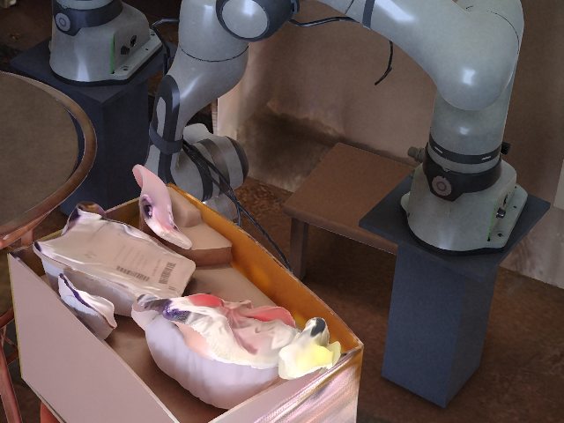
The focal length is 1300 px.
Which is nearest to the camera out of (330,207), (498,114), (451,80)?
(451,80)

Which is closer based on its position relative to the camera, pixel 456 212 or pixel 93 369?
pixel 93 369

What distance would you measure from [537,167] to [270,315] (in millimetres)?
1109

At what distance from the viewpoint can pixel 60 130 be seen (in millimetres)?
1990

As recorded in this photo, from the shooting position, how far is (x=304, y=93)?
2.60 metres

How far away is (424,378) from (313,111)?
24.57 inches

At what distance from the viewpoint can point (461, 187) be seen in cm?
196.9

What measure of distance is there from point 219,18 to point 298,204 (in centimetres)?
64.0

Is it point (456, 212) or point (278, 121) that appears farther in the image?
point (278, 121)

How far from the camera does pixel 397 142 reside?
2.56 meters

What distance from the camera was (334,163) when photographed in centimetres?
253.8

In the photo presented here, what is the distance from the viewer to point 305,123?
2641mm

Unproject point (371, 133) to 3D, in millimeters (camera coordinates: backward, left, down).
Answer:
(-2574, -177, -154)

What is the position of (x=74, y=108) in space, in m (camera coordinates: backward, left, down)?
(-2.021, 0.322, -0.159)

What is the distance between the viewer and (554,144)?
2.38 meters

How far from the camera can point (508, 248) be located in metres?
2.06

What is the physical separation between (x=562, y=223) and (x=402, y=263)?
1.497ft
